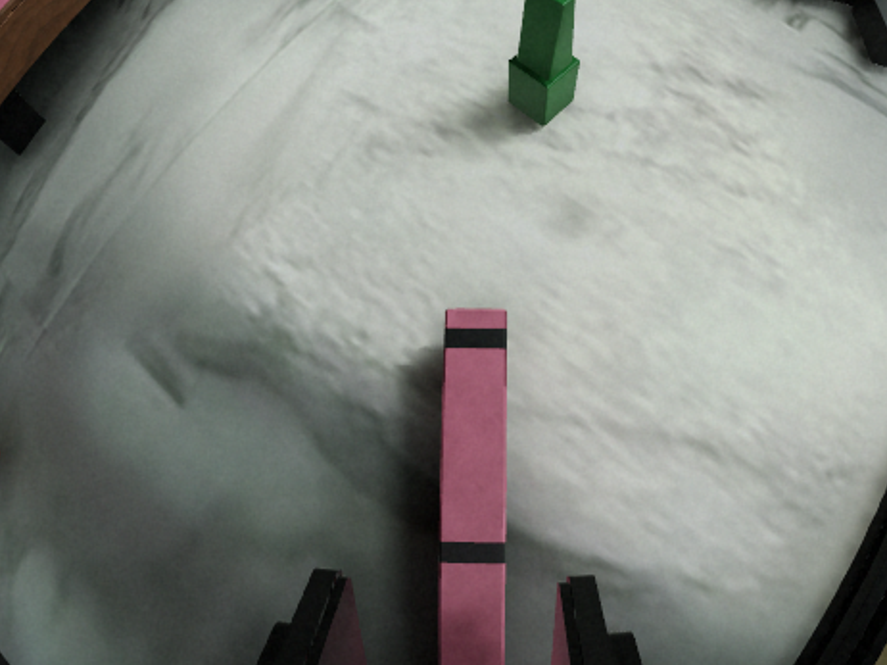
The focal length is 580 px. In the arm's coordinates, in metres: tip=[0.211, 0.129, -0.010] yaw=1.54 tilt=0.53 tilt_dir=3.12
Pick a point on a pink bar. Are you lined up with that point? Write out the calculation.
Pink bar: at (465, 510)
Spot straight below the gripper: (464, 591)
Offset right in the image ≈ 0.000 m
Offset up in the image ≈ 0.023 m
Image right, in the arm's axes = (cos(yaw), sin(yaw)) = (cos(1.54), sin(1.54)) = (0.031, 1.000)
Image up, in the arm's axes = (-sin(yaw), cos(yaw)) = (-1.000, 0.031)
Move = offset right × image right + offset up × image up = 0.000 × (0.031, 1.000) + 0.023 × (-1.000, 0.031) = (-0.023, 0.001) m
Goal = tip + move = (0.211, 0.129) + (-0.023, 0.001) = (0.188, 0.130) m
Length of the move = √((-0.023)² + 0.001²) = 0.023 m
Lined up (within 0.02 m)? 0.023 ≥ 0.02, so no
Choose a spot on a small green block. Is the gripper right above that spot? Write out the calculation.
Small green block: at (557, 70)
Spot straight below the gripper: (464, 591)
Offset right in the image ≈ 0.030 m
Offset up in the image ≈ 0.172 m
Image right, in the arm's axes = (cos(yaw), sin(yaw)) = (cos(1.54), sin(1.54)) = (0.031, 1.000)
Image up, in the arm's axes = (-sin(yaw), cos(yaw)) = (-1.000, 0.031)
Move = offset right × image right + offset up × image up = 0.030 × (0.031, 1.000) + 0.172 × (-1.000, 0.031) = (-0.171, 0.035) m
Goal = tip + move = (0.211, 0.129) + (-0.171, 0.035) = (0.040, 0.164) m
Length of the move = √((-0.171)² + 0.035²) = 0.175 m
Lined up (within 0.02 m)? 0.175 ≥ 0.02, so no
